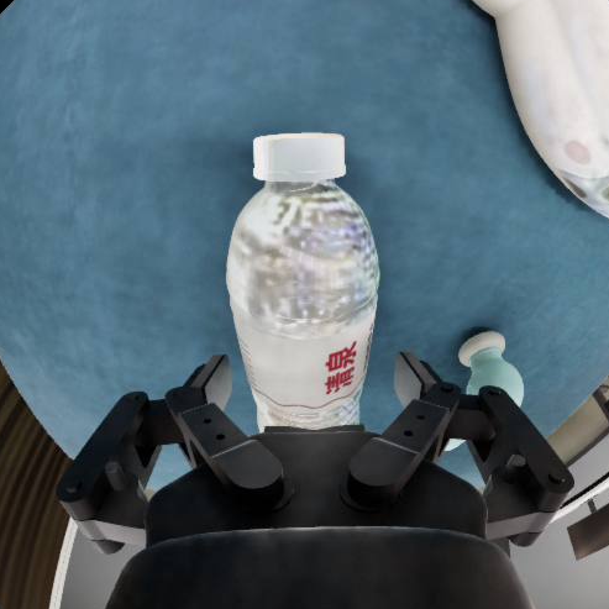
Depth to the spot at pixel (377, 201), please.
1. 538 mm
2. 1090 mm
3. 131 mm
4. 266 mm
3.
How far from the spot at pixel (387, 8) is the spot at pixel (198, 193)?
1. 200 mm
2. 121 mm
2.
How far back from the lens is the spot at pixel (404, 432)?
1. 138 mm
2. 264 mm
3. 72 mm
3.
camera to the spot at pixel (470, 518) distance pls
1. 12 mm
2. 6 mm
3. 24 mm
4. 46 mm
4.
Need depth of the spot at pixel (587, 130) from the camera.
1. 45 mm
2. 70 mm
3. 29 mm
4. 110 mm
2.
Determine whether the spot at pixel (387, 8) or the spot at pixel (500, 169) is closer to the camera.
1. the spot at pixel (387, 8)
2. the spot at pixel (500, 169)
1.
Can you tell how far the spot at pixel (198, 193) is from the camera?
1. 219 mm
2. 374 mm
3. 128 mm
3.
